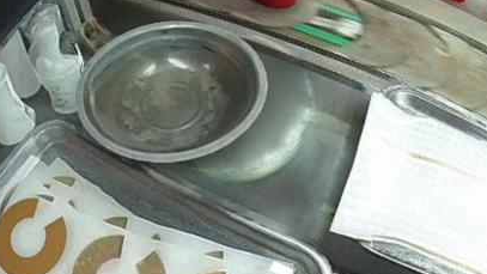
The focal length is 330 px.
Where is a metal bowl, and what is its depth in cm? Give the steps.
Pixel: (154, 115)
Edge pixels: (76, 107), (266, 75)
Size in the image = √((266 - 76)² + (107 - 75)²) = 193 px
Real size ≈ 20.3 cm
Depth = focal length × real size / size in the image = 330 × 20.3 / 193 = 34.7 cm
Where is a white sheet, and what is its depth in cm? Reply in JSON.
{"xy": [422, 190], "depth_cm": 26.5}
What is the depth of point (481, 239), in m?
0.228
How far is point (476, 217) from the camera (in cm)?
24.3
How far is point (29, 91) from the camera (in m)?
0.382
